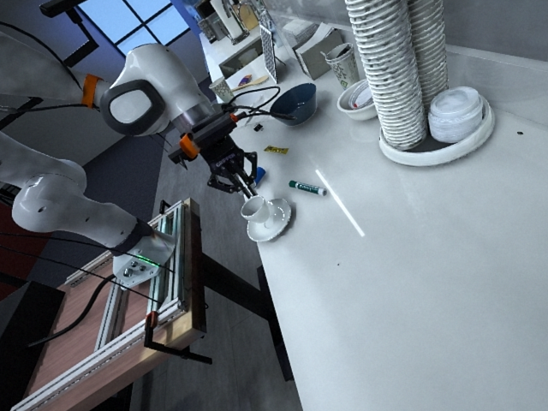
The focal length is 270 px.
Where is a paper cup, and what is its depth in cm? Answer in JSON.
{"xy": [342, 68], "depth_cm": 80.2}
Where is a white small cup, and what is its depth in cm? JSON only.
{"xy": [258, 213], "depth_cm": 56.0}
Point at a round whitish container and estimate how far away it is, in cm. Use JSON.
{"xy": [455, 110], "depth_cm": 48.7}
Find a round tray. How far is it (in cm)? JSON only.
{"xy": [439, 153], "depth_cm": 50.9}
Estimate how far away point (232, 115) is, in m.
0.482
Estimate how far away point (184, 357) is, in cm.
74.2
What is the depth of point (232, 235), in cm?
206.6
